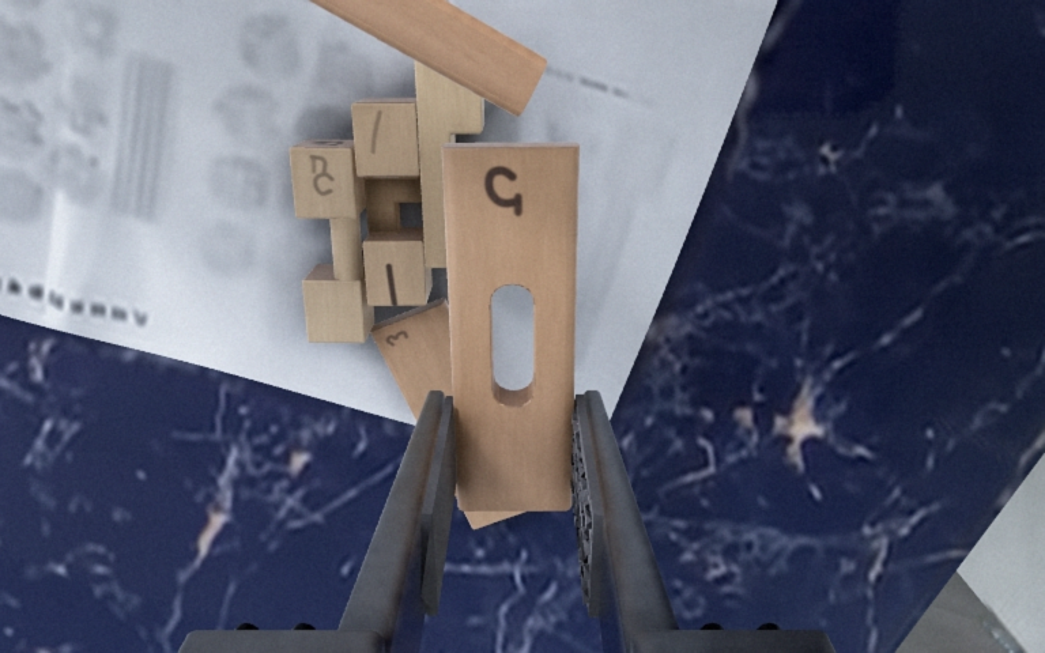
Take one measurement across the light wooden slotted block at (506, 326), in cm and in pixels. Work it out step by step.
True span ≈ 2.8 cm
Edge pixels: (450, 326), (575, 326)
Span in the image = 575 − 450 = 125 px
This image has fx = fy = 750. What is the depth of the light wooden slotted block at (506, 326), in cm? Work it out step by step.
Depth = focal length × true span / span in the image = 750 × 2.8 / 125 = 16.8 cm
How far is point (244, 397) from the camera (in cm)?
28.5
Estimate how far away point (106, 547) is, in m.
0.309
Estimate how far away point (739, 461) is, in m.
0.297
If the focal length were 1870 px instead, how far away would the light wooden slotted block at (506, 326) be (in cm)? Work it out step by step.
Depth = focal length × true span / span in the image = 1870 × 2.8 / 125 = 41.9 cm
